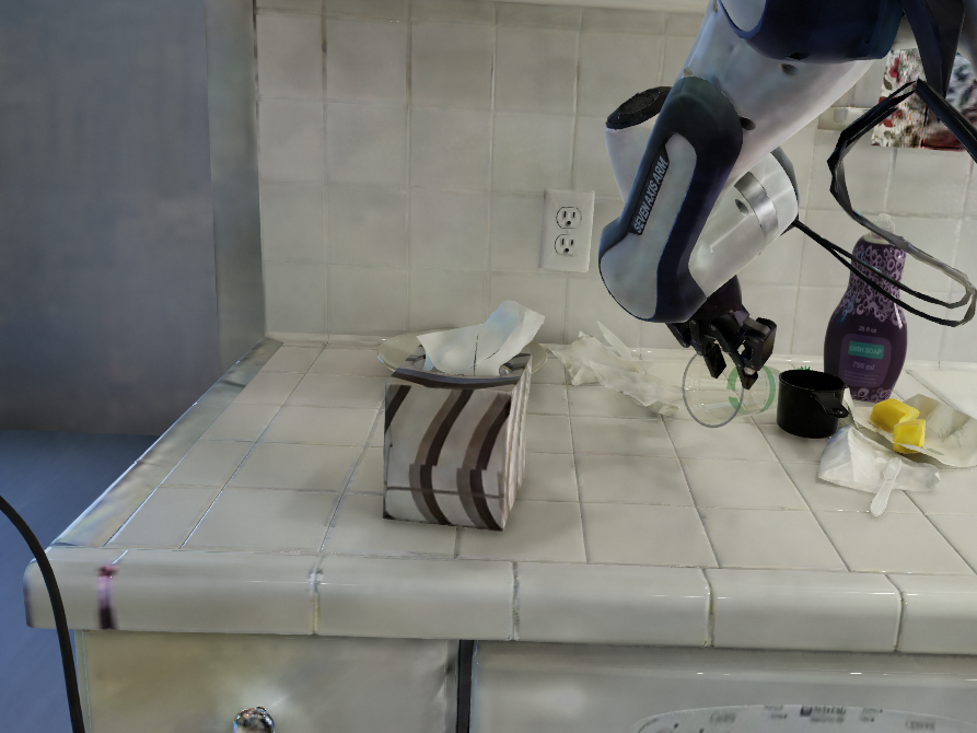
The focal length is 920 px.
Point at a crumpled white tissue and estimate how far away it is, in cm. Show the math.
Location: (839, 463)
Endpoints: (834, 433), (938, 471)
Size in pixels = √((938 - 834)² + (471 - 433)²) = 111 px
Physical size ≈ 12.0 cm
Depth = focal length · physical size / size in pixels = 920 · 12.0 / 111 = 99.5 cm
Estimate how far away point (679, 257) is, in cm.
67.1
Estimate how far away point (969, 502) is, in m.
0.92
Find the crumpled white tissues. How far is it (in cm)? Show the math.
Location: (641, 386)
Endpoints: (589, 366), (671, 401)
Size in pixels = √((671 - 589)² + (401 - 366)²) = 89 px
Physical size ≈ 11.2 cm
Depth = focal length · physical size / size in pixels = 920 · 11.2 / 89 = 115.8 cm
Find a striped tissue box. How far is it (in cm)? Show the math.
Location: (450, 442)
Endpoints: (447, 526), (458, 374)
Size in pixels = √((458 - 447)² + (526 - 374)²) = 152 px
Physical size ≈ 13.7 cm
Depth = focal length · physical size / size in pixels = 920 · 13.7 / 152 = 82.9 cm
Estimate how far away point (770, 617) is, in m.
0.74
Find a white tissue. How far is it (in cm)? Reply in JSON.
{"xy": [469, 340], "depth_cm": 82.2}
